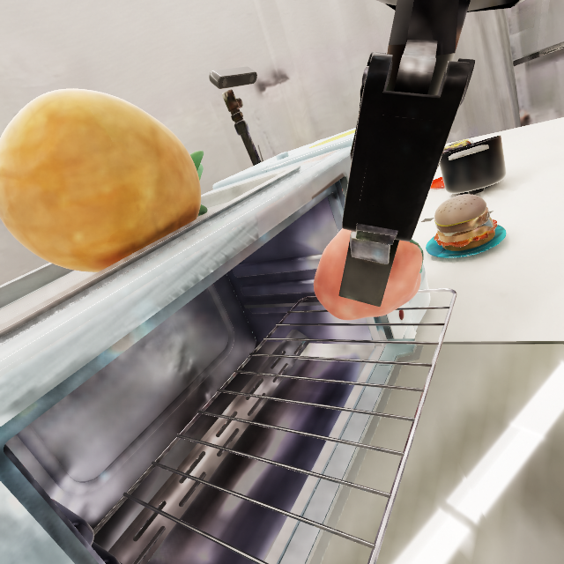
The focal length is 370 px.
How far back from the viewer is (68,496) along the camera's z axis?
0.796 feet

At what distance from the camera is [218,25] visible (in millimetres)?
1151

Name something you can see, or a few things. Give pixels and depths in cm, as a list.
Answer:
- grey tray (19, 303): 21.4 cm
- black container (483, 169): 67.2 cm

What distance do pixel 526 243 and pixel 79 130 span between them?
0.509 meters

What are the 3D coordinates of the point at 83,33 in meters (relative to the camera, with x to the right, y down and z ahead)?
(-0.517, -0.648, 0.957)

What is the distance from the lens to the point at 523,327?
33.4 cm

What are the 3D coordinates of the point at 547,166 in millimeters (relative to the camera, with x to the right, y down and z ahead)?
(509, -220, 704)

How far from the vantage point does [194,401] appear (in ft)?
1.083

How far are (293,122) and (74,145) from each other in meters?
1.316

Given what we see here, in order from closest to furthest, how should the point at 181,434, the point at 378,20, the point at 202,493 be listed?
1. the point at 181,434
2. the point at 202,493
3. the point at 378,20

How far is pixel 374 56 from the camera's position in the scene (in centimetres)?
10.0

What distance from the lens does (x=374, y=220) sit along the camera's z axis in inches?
5.17

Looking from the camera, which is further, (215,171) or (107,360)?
(215,171)

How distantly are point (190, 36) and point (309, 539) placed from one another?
129.9cm

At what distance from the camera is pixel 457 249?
1.645 feet

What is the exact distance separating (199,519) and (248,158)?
46.05 inches

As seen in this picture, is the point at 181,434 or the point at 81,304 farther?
the point at 181,434

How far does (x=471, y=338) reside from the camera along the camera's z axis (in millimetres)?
346
